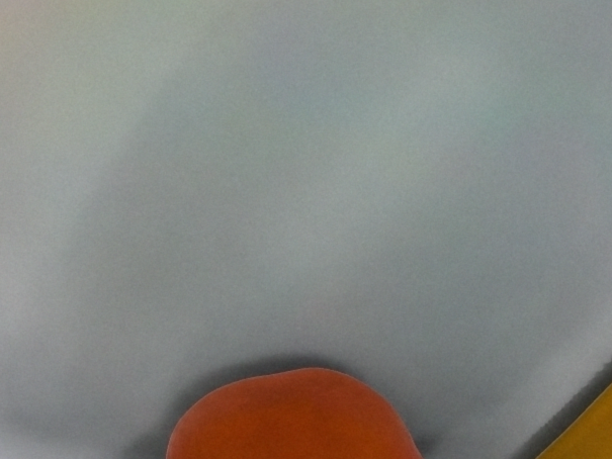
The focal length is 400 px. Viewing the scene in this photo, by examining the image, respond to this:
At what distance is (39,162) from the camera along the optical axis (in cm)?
9.6

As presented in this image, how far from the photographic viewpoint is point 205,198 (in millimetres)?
99

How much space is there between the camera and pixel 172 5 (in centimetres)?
8.9

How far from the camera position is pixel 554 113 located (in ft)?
0.32

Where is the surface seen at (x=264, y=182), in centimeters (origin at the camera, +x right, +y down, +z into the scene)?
(-1.0, -1.2, 9.9)

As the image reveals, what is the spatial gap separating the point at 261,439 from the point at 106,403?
0.221 ft

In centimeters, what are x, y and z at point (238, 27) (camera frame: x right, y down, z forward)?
(-1.7, -5.1, 9.1)

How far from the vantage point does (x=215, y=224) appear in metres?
0.10

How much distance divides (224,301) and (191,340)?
0.63 inches

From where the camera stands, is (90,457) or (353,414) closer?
(353,414)

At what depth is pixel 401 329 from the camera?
10.7cm

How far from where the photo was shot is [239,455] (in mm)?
75

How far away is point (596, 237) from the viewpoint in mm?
103

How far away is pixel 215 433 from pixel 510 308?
0.09m

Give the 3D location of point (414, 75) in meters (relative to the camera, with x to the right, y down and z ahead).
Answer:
(0.028, -0.040, 0.094)

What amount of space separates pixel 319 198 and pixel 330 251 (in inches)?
0.55

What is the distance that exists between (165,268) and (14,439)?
0.369 feet

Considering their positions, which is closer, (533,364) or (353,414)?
(353,414)

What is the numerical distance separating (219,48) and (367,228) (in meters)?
0.06

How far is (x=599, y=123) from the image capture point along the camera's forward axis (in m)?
0.10

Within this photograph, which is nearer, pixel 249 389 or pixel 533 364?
pixel 249 389
